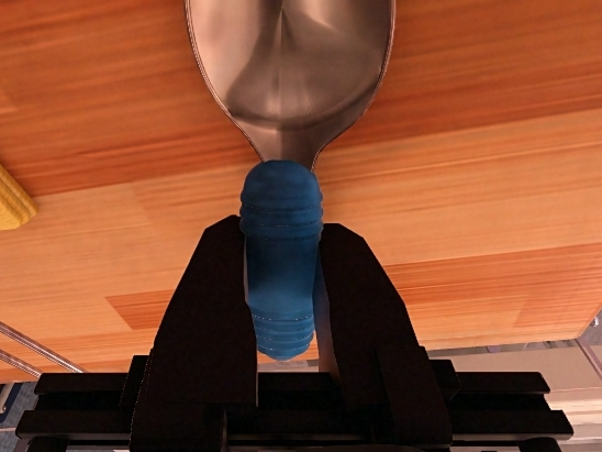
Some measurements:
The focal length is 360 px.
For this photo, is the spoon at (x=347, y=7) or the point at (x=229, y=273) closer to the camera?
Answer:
That's the spoon at (x=347, y=7).
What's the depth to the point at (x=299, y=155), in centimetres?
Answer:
I'd say 7.6 cm.
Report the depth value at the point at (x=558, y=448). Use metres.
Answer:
Maybe 0.071 m.
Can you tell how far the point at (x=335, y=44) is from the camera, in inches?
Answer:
2.5 in from the camera.
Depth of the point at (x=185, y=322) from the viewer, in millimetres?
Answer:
Maybe 70 mm.
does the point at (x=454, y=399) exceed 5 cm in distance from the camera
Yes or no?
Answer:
yes
